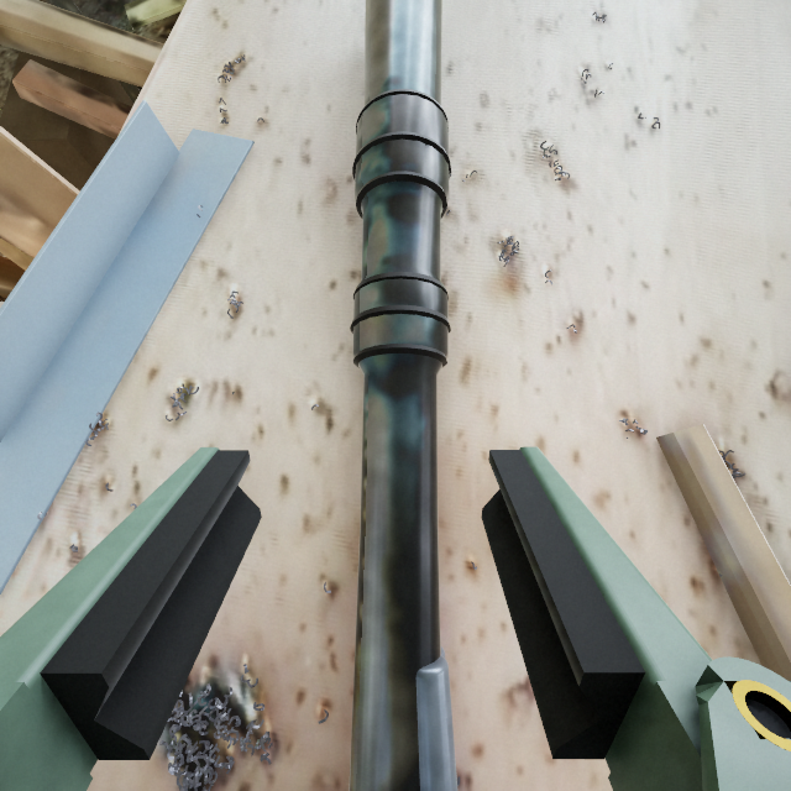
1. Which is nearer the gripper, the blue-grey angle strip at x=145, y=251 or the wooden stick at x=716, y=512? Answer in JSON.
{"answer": "wooden stick"}
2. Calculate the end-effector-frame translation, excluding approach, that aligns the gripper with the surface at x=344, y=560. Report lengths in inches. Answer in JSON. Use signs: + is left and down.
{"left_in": 0.4, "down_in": 1.7}
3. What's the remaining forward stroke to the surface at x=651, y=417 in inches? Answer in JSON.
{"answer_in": 1.5}
